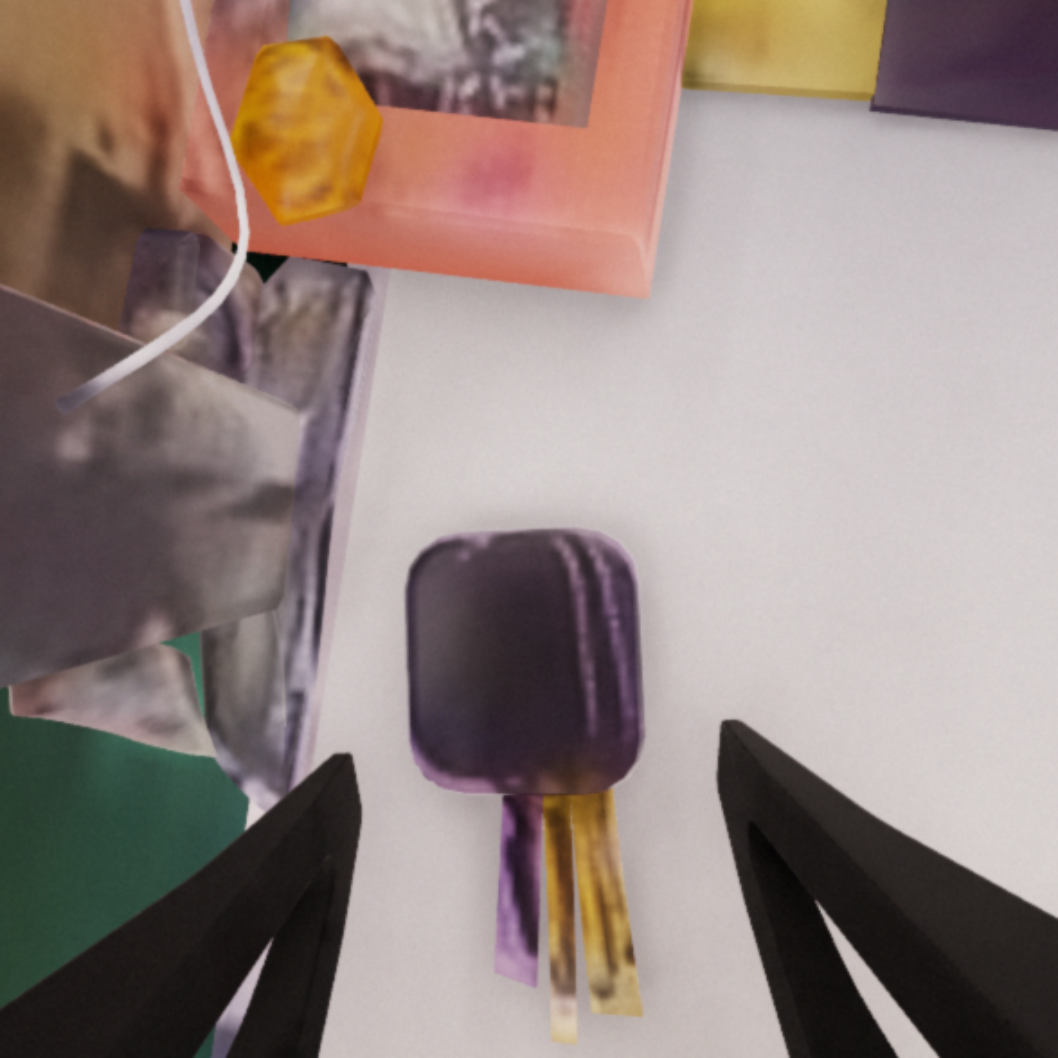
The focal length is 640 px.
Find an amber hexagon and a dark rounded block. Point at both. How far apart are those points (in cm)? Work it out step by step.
Amber hexagon: at (328, 117), depth ~ 10.5 cm
Dark rounded block: at (542, 614), depth ~ 11.7 cm
Offset across the image ~ 9.1 cm
Depth offset = 11.7 - 10.5 = 1.2 cm
Total distance = sqrt(offset across the image**2 + depth offset**2) = sqrt(9.1**2 + 1.2**2) = 9.2 cm
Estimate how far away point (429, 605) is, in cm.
11.9
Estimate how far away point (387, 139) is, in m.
0.11
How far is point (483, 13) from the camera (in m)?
0.11
